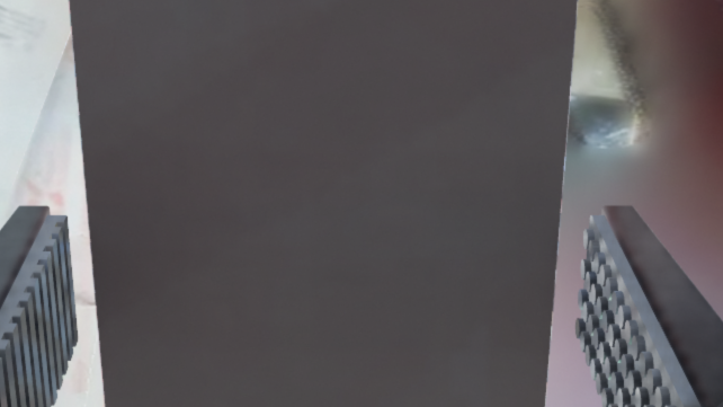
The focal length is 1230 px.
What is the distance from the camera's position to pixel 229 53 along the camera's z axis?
0.575 ft

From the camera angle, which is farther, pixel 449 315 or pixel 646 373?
pixel 449 315

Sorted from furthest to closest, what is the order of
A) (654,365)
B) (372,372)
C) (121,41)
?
(372,372)
(121,41)
(654,365)

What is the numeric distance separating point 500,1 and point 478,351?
0.185 ft

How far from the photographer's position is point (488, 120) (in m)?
0.180

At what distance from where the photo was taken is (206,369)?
7.72 inches

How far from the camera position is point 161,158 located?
0.181 meters

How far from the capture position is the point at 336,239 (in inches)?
7.38

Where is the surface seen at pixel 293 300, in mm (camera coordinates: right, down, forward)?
(-11, 15, 192)

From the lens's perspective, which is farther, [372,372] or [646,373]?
[372,372]

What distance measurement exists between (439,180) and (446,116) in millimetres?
10

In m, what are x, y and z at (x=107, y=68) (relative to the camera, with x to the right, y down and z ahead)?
(-0.036, -0.019, 0.175)

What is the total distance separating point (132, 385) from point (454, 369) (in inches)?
2.03

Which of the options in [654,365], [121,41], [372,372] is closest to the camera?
[654,365]

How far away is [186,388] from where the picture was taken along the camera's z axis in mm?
198

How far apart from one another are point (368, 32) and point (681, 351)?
61 millimetres

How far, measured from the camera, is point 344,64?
176 millimetres

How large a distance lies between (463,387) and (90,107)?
0.241ft

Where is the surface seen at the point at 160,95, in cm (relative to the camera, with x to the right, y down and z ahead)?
(-2.9, -1.6, 17.7)

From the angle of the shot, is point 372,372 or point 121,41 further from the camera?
point 372,372

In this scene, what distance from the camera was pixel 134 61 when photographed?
0.175 m

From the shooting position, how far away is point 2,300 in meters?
0.160

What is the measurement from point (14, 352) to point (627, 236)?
8.7cm
